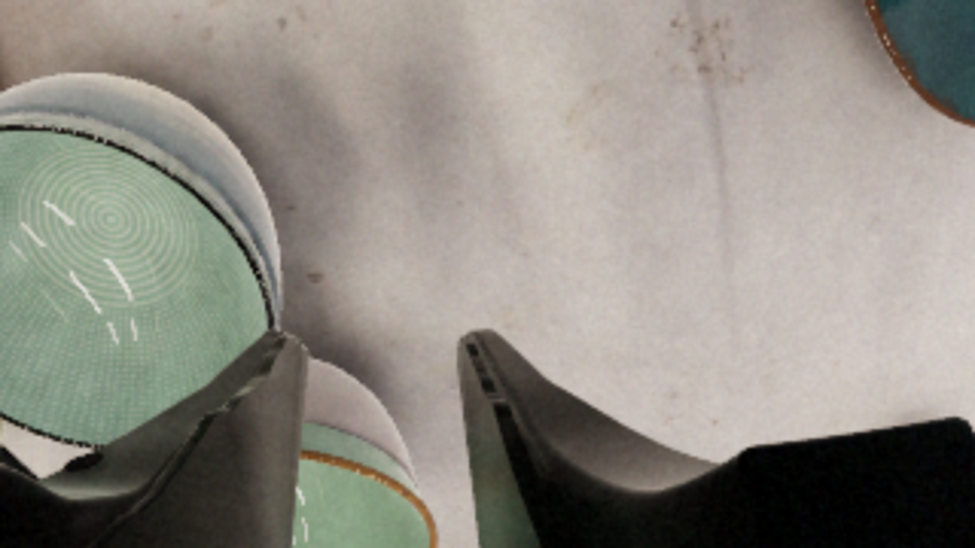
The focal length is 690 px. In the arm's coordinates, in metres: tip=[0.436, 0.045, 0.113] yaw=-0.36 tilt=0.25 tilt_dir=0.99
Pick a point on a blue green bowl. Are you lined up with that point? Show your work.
Blue green bowl: at (92, 299)
Going straight down, the gripper lands at: (368, 135)
Gap right in the image ~ -0.095 m
Gap up in the image ~ -0.040 m
Image right, in the arm's axes = (cos(yaw), sin(yaw)) = (cos(-0.36), sin(-0.36)) = (0.936, -0.352)
Image up, in the arm's axes = (-sin(yaw), cos(yaw)) = (0.352, 0.936)
Move = gap right * image right + gap up * image up = -0.095 * (0.936, -0.352) + (-0.040) * (0.352, 0.936) = (-0.103, -0.004) m
New position = tip + move = (0.436, 0.045) + (-0.103, -0.004) = (0.333, 0.041) m
Distance to move = sqrt((-0.103)**2 + (-0.004)**2) = 0.103 m
Lined up (within 0.02 m)? 0.103 >= 0.02, so no
